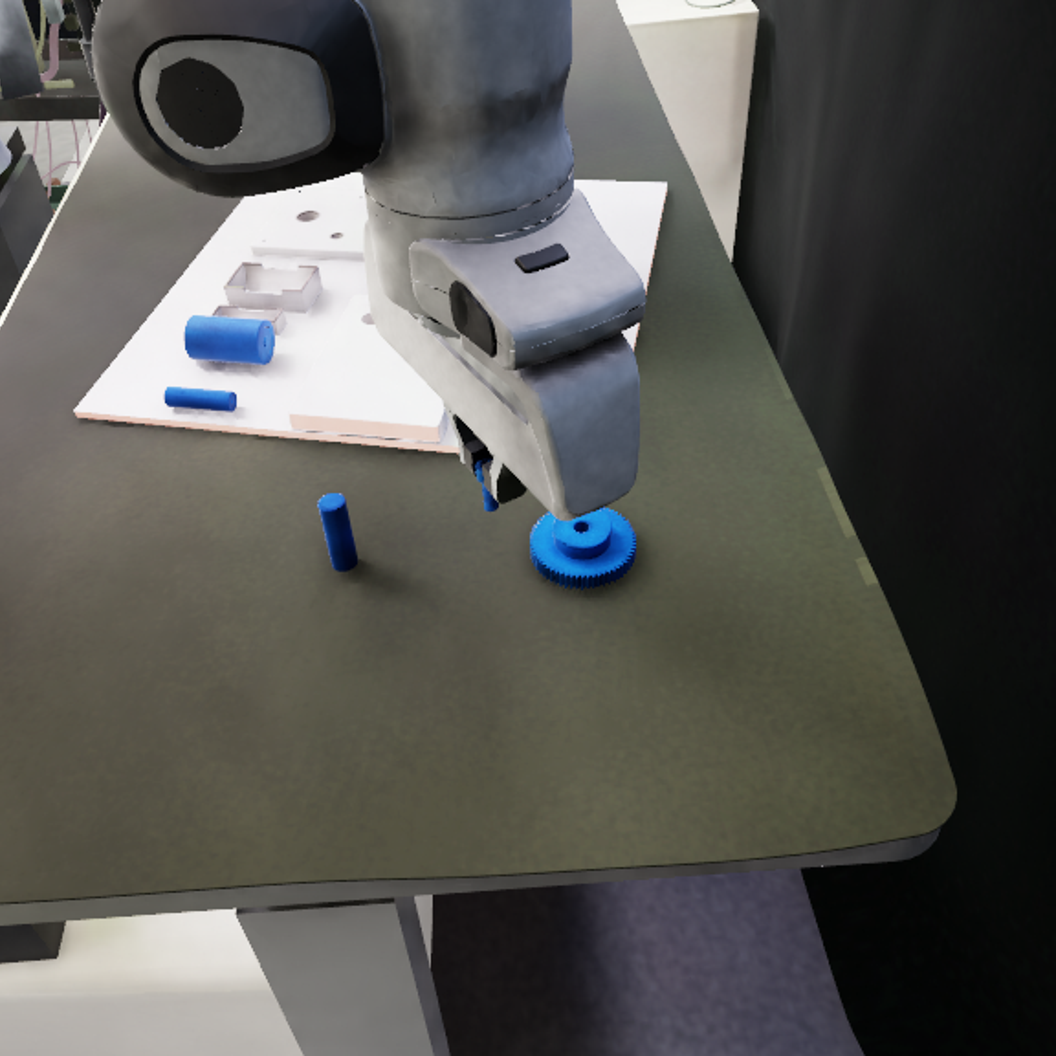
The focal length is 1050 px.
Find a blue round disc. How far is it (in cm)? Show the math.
Location: (567, 558)
Opposite edges: (530, 553), (635, 546)
Size in the image = sqrt((635 - 530)^2 + (553 - 546)^2) = 105 px
Actual size: about 6.1 cm
Depth = focal length * actual size / size in the image = 1050 * 6.1 / 105 = 61.0 cm
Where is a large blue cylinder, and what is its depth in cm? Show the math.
Location: (248, 347)
Opposite edges: (183, 336), (274, 342)
Size in the image = sqrt((274 - 183)^2 + (342 - 336)^2) = 91 px
Actual size: about 6.5 cm
Depth = focal length * actual size / size in the image = 1050 * 6.5 / 91 = 75.0 cm
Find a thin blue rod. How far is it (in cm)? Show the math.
Location: (206, 402)
Opposite edges: (163, 395), (236, 402)
Size in the image = sqrt((236 - 163)^2 + (402 - 395)^2) = 73 px
Actual size: about 5.2 cm
Depth = focal length * actual size / size in the image = 1050 * 5.2 / 73 = 74.8 cm
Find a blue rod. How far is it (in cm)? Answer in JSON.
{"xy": [327, 510], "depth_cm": 59.1}
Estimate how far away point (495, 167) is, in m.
0.40
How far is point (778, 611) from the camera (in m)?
0.58
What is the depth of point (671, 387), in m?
0.73
